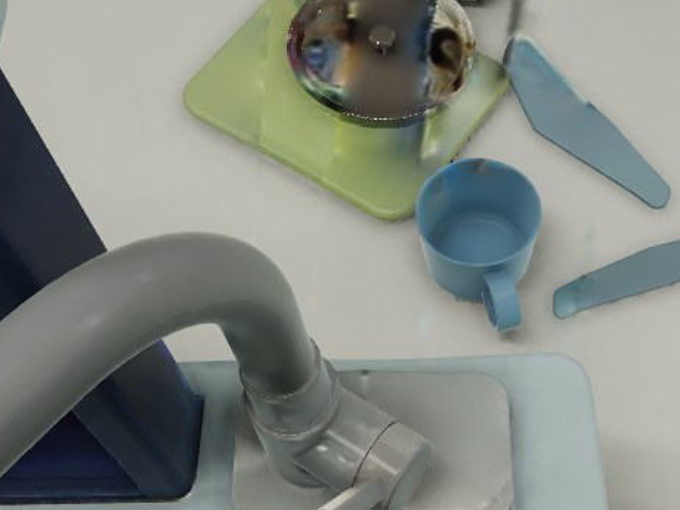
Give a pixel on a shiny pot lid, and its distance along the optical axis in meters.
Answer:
(370, 53), 0.524 meters

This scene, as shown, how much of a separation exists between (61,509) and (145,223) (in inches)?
8.05

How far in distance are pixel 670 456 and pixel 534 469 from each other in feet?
0.428

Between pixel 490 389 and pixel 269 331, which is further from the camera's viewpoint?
pixel 490 389

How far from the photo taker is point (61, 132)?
53.8 cm

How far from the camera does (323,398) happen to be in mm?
268

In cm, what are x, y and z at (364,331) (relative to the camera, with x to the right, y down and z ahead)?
(1.1, 3.6, 46.0)

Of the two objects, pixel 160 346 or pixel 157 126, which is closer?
pixel 160 346

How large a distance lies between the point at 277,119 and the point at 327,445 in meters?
0.273

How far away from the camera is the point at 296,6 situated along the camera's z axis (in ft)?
1.819

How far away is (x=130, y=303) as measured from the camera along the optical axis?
0.180 metres

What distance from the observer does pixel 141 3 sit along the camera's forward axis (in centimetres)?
57.8

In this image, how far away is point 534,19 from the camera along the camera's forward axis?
21.33 inches

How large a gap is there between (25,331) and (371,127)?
353 mm

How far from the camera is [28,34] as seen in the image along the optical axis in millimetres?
575

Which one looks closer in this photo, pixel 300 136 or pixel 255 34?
pixel 300 136

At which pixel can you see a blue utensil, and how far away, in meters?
[553,89], 0.513 meters

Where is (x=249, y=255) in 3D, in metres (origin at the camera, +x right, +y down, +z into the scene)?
(-0.019, 0.000, 0.210)

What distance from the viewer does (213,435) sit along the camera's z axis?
33.0 cm

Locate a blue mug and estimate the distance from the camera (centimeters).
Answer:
[470, 229], 47.8 centimeters

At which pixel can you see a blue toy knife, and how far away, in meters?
[577, 299], 0.451 meters
